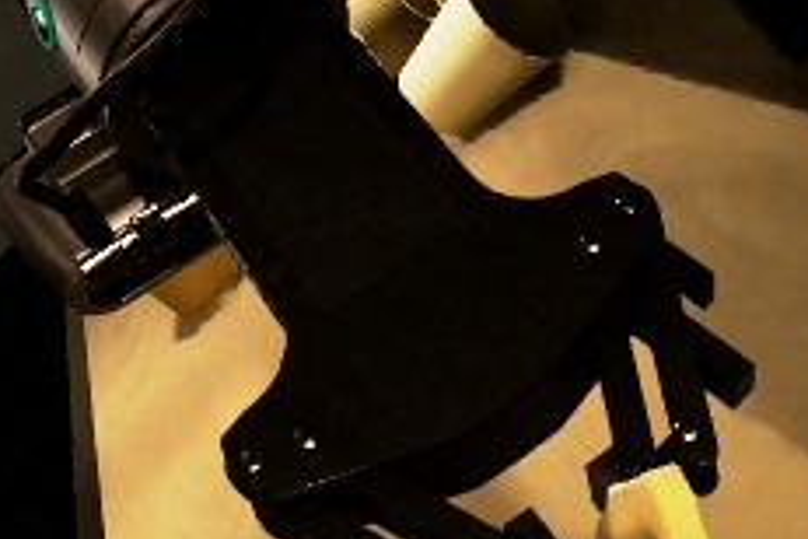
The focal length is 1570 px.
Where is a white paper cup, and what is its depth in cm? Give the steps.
Location: (445, 89)
Opposite edges: (446, 3), (513, 92)
Apparent size = √((513 − 446)² + (92 − 3)²) = 111 px
Physical size ≈ 6.2 cm
Distance = focal length × physical size / apparent size = 1570 × 6.2 / 111 = 87.7 cm
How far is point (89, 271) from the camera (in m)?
0.300
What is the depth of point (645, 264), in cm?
27.4
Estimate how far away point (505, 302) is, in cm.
27.2
